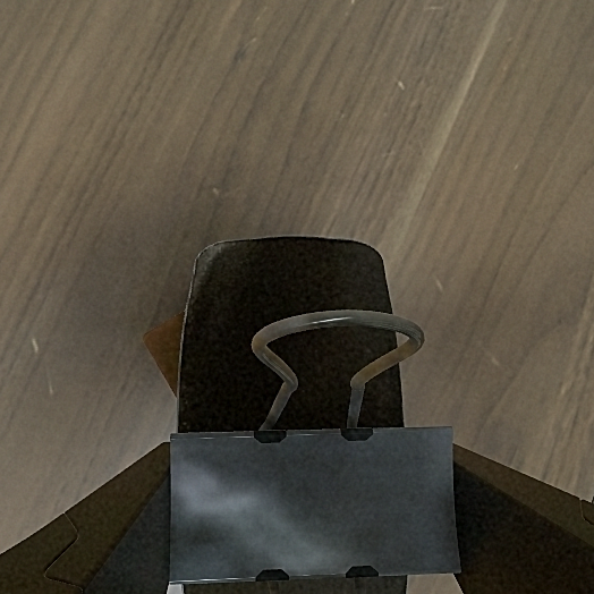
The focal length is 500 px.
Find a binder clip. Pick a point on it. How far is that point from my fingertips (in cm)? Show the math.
Where the fingertips would meet: pixel (292, 463), depth ≈ 10.7 cm
Binder clip: pixel (340, 476), depth ≈ 8.8 cm
Ahead = object depth − fingertip depth = 8.8 − 10.7 = -1.9 cm
Right of the fingertips ≈ 0.8 cm
Down from the fingertips ≈ -0.4 cm
Total distance = √(ahead² + right² + down²) = √((-1.9)² + 0.8² + (-0.4)²) = 2.1 cm
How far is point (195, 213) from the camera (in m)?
0.204
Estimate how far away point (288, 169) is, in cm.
20.8
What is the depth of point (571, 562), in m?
0.063
